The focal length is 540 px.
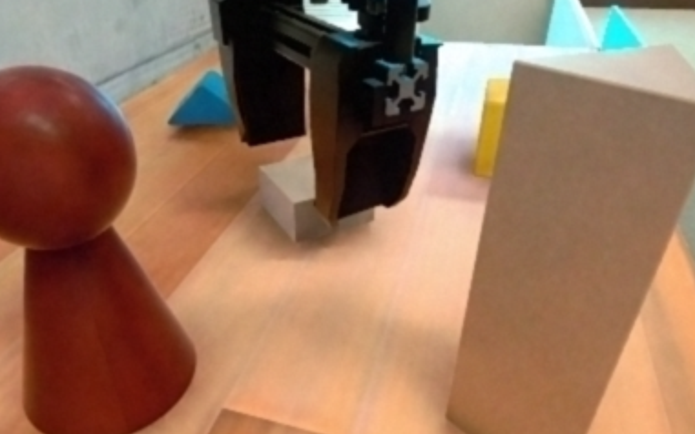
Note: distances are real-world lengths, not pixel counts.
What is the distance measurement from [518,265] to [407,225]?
0.308 feet

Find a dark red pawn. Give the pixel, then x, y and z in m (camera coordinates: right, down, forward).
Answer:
[64, 170], at (-0.044, -0.007, 0.080)

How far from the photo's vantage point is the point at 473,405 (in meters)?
0.104

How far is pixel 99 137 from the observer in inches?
3.31

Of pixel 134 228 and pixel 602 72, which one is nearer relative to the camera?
pixel 602 72

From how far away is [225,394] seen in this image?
116 millimetres

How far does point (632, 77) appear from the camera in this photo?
68 mm

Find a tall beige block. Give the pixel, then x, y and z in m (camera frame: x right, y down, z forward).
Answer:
(635, 112), at (0.033, -0.012, 0.066)

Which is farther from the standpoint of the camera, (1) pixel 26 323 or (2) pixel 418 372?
(2) pixel 418 372

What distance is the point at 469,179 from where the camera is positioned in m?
0.207

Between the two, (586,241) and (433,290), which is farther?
(433,290)

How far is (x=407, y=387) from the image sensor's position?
120mm

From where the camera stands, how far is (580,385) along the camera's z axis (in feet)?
0.277

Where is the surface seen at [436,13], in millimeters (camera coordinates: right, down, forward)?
(109, -254, 699)

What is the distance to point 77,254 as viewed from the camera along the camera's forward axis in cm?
9.4

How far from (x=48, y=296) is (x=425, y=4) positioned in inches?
3.87

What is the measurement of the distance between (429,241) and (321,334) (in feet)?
0.175

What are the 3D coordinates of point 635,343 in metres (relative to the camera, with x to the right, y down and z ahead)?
(0.068, 0.031, 0.134)

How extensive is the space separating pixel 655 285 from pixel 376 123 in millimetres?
93
